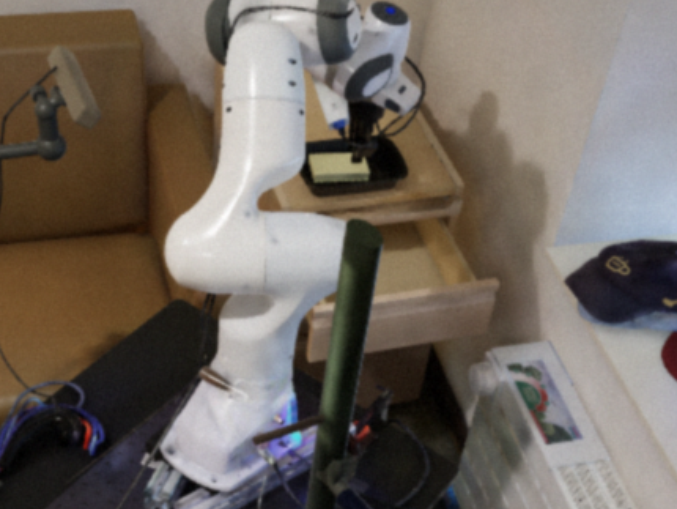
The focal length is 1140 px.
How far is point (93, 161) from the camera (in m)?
2.47
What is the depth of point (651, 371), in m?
1.99
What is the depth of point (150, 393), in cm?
187.3
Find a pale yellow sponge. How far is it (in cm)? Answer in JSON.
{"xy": [331, 170], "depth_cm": 230.8}
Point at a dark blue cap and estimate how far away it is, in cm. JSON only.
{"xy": [602, 284], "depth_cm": 204.6}
